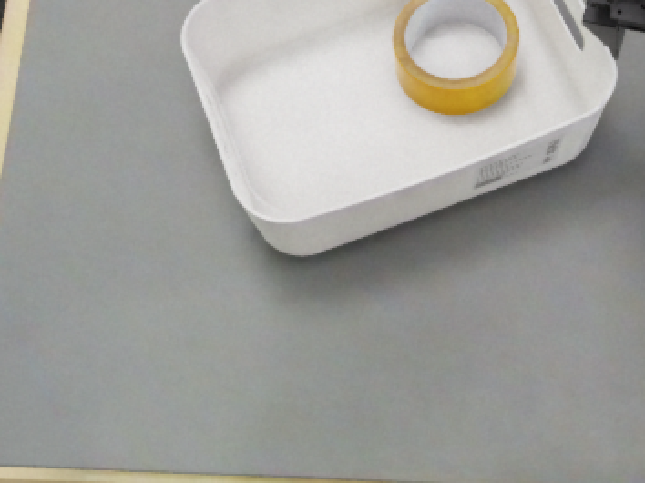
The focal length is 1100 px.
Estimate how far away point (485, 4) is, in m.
0.840
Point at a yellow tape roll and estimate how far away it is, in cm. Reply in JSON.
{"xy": [427, 13], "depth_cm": 85.6}
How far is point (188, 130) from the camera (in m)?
0.873
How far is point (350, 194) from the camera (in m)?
0.828
